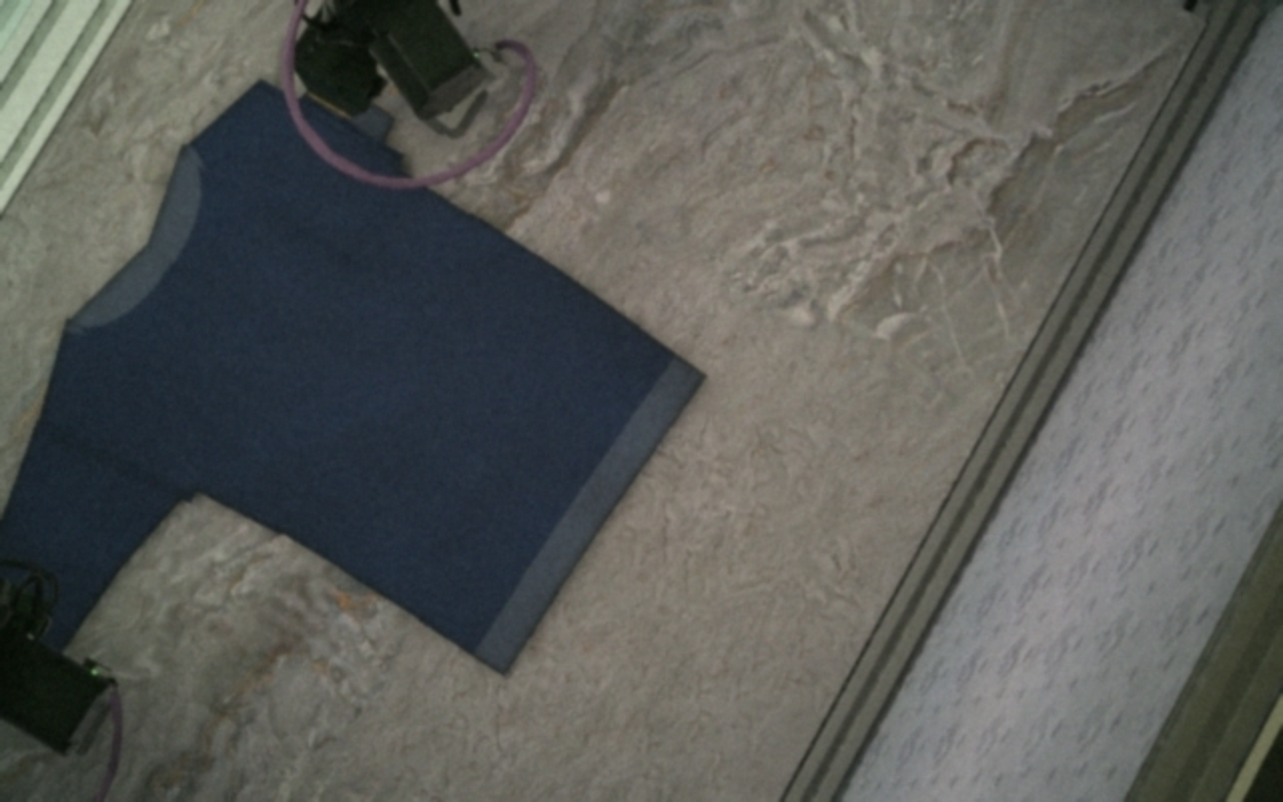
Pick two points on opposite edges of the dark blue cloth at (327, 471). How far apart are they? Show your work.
Real size ≈ 40.3 cm
Edge pixels: (80, 306), (543, 616)
Size in the image = √((543 - 80)² + (616 - 306)²) = 557 px
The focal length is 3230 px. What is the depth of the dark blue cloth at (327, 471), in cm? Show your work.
Depth = focal length × real size / size in the image = 3230 × 40.3 / 557 = 233.7 cm
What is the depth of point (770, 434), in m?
2.386
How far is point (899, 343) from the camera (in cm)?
240.6
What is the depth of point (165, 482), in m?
2.329
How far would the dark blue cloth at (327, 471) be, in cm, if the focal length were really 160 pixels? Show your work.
Depth = focal length × real size / size in the image = 160 × 40.3 / 557 = 11.6 cm
